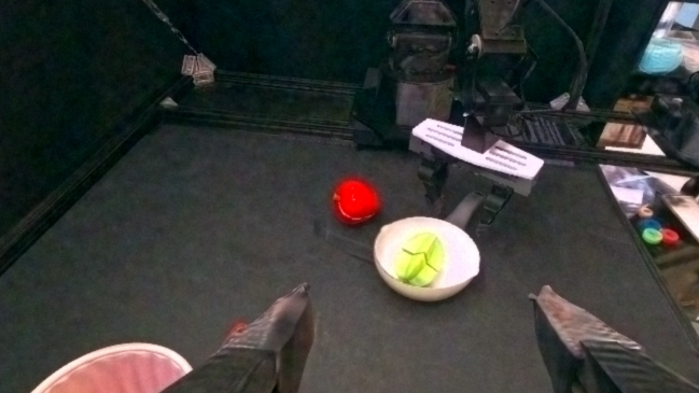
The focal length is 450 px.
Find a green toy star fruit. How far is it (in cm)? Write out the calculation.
Position in the image: (413, 268)
Endpoints: (394, 266), (438, 272)
Size in the image = sqrt((438 - 394)**2 + (272 - 266)**2) = 44 px
Actual size ~ 4.9 cm
Depth = focal length * actual size / size in the image = 450 * 4.9 / 44 = 50.1 cm
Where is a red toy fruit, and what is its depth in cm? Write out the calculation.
Position in the image: (349, 198)
Endpoints: (341, 185), (371, 215)
Size in the image = sqrt((371 - 341)**2 + (215 - 185)**2) = 42 px
Actual size ~ 5.4 cm
Depth = focal length * actual size / size in the image = 450 * 5.4 / 42 = 57.9 cm
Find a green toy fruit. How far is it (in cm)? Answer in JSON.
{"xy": [429, 241], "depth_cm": 50.9}
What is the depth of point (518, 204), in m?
0.660
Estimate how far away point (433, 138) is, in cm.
52.4
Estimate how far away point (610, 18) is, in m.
0.845
